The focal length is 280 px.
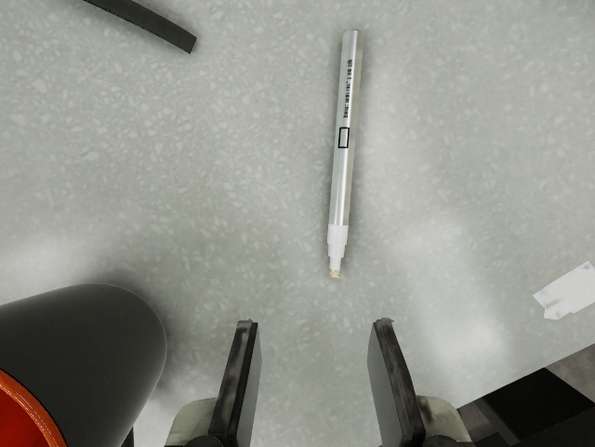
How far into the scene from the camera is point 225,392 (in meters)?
0.080

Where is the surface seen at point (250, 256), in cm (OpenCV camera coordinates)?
(-2.7, 1.9, 16.3)

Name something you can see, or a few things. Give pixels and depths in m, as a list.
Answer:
- silver marker (338, 220): 0.149 m

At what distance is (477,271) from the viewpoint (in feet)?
0.539

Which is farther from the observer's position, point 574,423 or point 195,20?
point 574,423

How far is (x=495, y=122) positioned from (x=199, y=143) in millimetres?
165

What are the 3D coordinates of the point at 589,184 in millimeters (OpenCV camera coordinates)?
(168, -22, 160)

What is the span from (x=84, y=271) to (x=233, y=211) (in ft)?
0.302

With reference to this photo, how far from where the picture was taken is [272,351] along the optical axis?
0.553 ft

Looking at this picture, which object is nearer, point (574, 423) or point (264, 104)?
point (264, 104)

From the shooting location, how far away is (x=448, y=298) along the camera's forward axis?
0.545ft

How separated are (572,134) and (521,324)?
11.3 centimetres

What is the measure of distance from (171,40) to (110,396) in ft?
0.531

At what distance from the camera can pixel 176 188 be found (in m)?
0.158

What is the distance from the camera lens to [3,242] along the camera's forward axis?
16.1 cm

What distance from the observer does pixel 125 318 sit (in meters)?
0.137

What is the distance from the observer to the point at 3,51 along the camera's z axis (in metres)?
0.150
